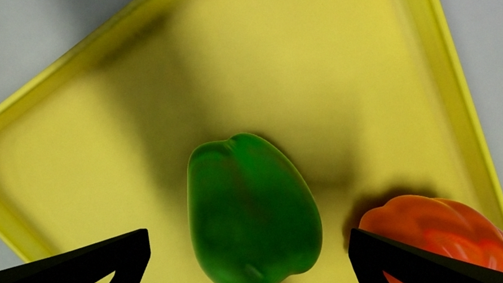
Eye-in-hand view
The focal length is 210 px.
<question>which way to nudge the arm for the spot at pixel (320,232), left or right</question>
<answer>For the spot at pixel (320,232), it's right.</answer>
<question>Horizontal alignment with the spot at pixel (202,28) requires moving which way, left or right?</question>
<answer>The spot at pixel (202,28)? left.</answer>
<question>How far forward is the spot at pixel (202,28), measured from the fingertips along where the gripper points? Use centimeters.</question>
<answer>5.8 centimeters in the pointing direction.</answer>
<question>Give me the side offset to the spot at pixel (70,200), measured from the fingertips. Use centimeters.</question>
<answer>Something like 13.2 centimeters to the left.</answer>
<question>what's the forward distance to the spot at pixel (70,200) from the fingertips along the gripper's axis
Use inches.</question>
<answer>Around 2.3 inches forward.</answer>
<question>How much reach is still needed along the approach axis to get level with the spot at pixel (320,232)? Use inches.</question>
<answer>Close to 0.5 inches.</answer>
